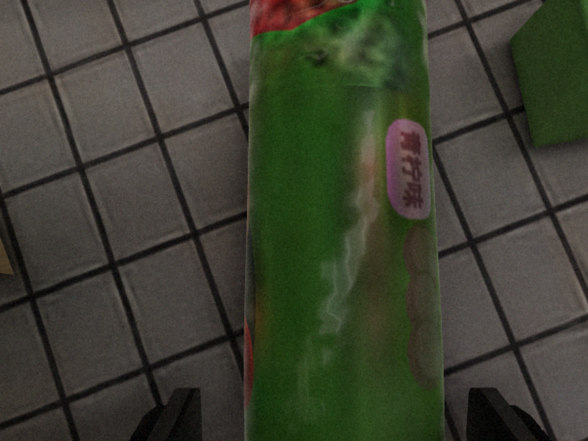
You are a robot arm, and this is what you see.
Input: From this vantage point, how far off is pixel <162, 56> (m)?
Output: 0.195 m
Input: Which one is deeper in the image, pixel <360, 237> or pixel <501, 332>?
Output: Pixel <501, 332>
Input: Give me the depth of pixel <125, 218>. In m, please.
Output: 0.189 m
